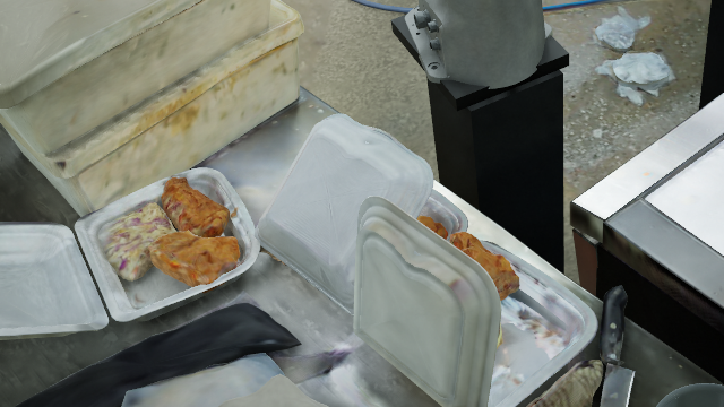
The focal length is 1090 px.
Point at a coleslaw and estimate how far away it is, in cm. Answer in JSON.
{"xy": [131, 260], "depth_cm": 129.6}
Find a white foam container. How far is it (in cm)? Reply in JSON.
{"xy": [451, 357], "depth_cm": 100.4}
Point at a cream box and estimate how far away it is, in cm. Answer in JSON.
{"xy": [217, 25], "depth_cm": 131.5}
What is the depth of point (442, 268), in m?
0.98
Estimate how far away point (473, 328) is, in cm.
97.7
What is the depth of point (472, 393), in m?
1.02
